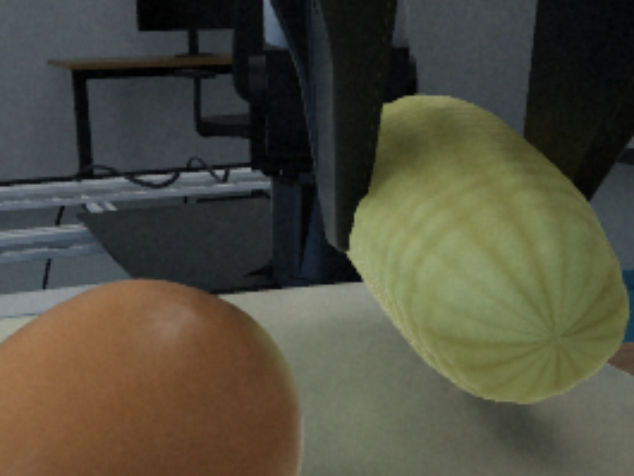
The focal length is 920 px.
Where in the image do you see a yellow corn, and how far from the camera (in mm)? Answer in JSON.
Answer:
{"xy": [462, 190], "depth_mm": 116}

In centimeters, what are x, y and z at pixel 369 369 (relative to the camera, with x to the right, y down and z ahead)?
(0.9, 2.2, 15.4)

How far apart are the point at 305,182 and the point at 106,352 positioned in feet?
1.325

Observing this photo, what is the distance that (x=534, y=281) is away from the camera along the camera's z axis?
0.103m

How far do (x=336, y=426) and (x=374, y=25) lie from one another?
0.056 m

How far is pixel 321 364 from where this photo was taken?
0.510ft

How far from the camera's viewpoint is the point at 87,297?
0.084 m

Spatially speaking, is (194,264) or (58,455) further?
(194,264)

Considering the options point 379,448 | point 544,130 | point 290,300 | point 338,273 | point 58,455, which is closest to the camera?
point 58,455

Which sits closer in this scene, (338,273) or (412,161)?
(412,161)

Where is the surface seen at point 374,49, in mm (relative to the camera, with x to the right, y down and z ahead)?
(7, -23, 113)

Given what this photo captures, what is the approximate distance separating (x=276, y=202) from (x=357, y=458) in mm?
370

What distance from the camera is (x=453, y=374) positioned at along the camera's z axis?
0.114 m

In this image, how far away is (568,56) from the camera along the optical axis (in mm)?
140

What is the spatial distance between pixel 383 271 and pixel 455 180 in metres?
0.015

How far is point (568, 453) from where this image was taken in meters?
0.123

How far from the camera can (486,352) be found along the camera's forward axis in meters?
0.106

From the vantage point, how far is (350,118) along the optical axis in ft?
0.398
